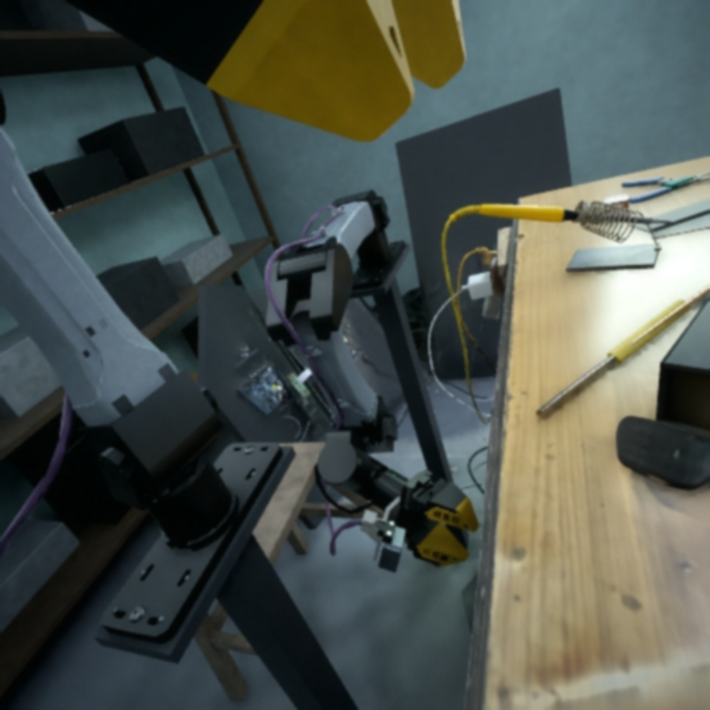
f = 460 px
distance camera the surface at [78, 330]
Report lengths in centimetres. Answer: 30.3
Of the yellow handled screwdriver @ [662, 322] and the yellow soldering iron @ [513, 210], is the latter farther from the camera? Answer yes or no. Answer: Yes.
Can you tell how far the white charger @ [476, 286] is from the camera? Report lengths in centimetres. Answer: 100.0
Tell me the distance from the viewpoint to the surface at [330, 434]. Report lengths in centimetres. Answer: 62.7
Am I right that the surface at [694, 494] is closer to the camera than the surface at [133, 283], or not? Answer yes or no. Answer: Yes.
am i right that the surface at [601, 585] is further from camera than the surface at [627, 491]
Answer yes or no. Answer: No.
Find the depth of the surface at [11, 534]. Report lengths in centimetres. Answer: 33.5
